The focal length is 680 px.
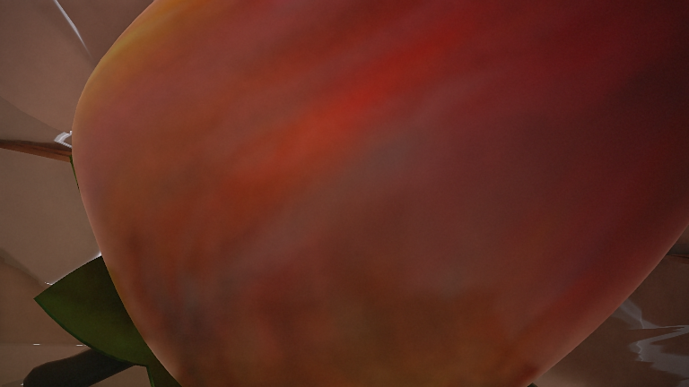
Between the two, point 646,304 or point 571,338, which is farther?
point 646,304

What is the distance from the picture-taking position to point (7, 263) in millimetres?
107

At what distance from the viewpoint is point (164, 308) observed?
4.8 cm

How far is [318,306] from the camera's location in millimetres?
45

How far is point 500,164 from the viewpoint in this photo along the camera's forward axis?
0.05 m

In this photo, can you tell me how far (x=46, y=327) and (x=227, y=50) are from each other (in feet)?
0.25

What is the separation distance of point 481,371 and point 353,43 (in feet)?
0.09

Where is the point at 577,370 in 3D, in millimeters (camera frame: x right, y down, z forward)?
(40, 30, 116)

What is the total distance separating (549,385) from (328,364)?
0.271 feet

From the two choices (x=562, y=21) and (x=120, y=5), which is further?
(x=120, y=5)

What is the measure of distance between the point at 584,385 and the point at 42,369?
0.09 meters

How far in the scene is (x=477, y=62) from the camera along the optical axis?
1.77 inches

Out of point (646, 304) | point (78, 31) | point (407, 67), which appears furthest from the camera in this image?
point (646, 304)

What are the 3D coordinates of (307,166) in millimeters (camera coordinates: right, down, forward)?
(-2, -2, 44)

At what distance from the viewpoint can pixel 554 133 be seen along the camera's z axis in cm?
4.7

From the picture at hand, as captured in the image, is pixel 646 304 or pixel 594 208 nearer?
pixel 594 208

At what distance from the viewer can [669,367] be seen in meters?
0.11

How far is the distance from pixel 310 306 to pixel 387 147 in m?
0.01

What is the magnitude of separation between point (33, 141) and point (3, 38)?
0.056ft

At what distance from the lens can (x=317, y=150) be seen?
44mm

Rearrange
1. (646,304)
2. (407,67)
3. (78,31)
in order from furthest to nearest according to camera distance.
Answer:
1. (646,304)
2. (78,31)
3. (407,67)

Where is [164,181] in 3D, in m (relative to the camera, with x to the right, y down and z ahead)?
(-0.012, -0.001, 0.047)

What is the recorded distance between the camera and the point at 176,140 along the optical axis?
4.7 cm
